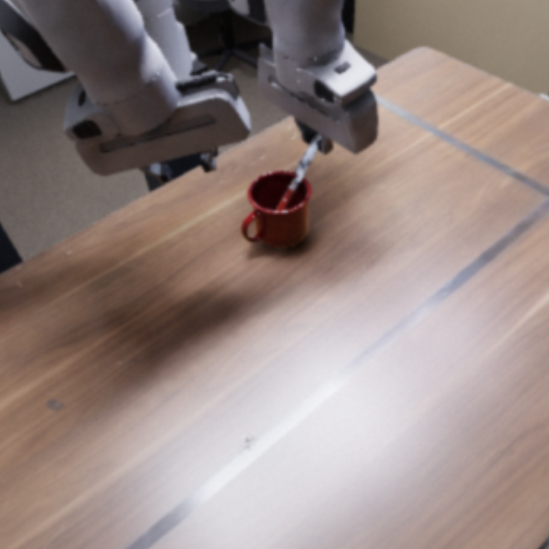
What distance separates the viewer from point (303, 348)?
0.727 metres

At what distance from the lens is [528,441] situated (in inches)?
24.87

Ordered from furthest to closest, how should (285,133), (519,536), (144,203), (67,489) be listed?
(285,133) → (144,203) → (67,489) → (519,536)

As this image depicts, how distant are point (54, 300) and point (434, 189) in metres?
0.611

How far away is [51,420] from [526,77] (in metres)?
2.295

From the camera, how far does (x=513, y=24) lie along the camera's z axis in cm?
222.0

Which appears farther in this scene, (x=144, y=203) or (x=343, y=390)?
(x=144, y=203)

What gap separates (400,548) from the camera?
22.36 inches

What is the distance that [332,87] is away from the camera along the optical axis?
653 millimetres

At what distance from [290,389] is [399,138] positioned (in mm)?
533

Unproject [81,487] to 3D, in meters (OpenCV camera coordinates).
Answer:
(-0.218, 0.240, 0.625)

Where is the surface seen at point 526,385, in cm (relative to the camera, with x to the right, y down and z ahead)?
(30.0, 13.2, 67.5)

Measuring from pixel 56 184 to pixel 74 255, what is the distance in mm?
1654

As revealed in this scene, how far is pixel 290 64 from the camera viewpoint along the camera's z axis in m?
0.670

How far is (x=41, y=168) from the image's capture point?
2.437 m

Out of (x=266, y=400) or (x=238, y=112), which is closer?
(x=238, y=112)

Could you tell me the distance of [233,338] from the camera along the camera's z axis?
29.26 inches
